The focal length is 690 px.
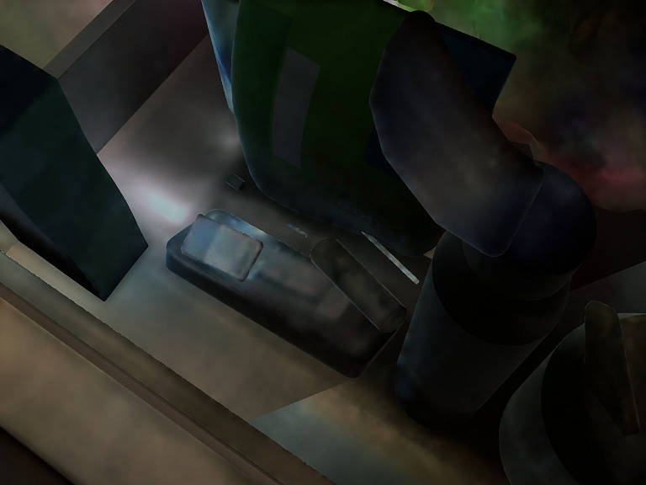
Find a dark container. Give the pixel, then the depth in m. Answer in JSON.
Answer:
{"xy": [498, 321], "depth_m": 0.277}

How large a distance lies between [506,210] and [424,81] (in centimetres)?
5.0

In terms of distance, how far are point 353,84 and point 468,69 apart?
70mm

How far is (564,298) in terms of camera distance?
281 mm

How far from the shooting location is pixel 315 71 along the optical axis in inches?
16.21

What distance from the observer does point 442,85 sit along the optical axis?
0.225 meters

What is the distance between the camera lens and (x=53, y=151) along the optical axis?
15.51 inches

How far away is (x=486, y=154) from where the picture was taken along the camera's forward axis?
21.9 centimetres

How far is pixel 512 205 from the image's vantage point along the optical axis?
0.220 meters

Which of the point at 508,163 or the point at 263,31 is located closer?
the point at 508,163

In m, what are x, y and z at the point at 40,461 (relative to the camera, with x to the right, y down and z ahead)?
(-0.205, 0.159, 0.502)

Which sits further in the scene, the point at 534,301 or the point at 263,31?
the point at 263,31

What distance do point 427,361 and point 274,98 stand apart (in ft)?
0.624

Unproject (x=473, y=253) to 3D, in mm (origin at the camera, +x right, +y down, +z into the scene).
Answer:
(57, 4, 261)

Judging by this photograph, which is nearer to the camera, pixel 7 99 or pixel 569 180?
pixel 569 180

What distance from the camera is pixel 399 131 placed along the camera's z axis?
231mm

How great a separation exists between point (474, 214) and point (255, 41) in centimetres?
25.1

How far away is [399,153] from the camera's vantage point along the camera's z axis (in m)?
0.234
